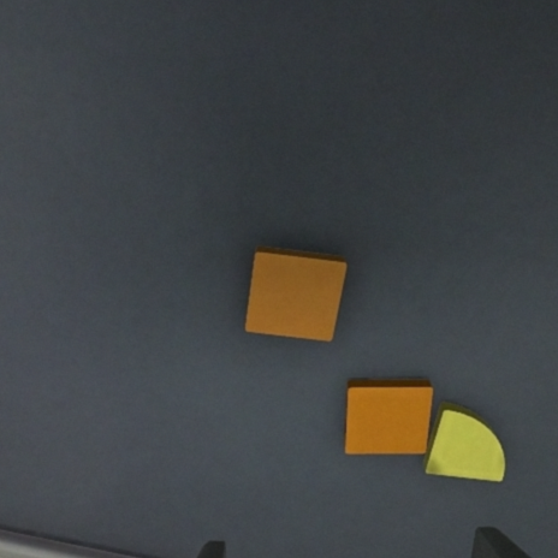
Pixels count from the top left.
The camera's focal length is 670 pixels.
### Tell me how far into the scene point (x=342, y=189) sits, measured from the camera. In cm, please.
That's 17 cm.

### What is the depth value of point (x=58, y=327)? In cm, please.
About 19 cm from the camera.

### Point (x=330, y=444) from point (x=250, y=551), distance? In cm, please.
It comes to 5 cm.

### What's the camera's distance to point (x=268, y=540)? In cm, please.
The depth is 23 cm.

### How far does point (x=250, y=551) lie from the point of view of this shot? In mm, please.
231 mm.

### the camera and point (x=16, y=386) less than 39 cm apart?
yes

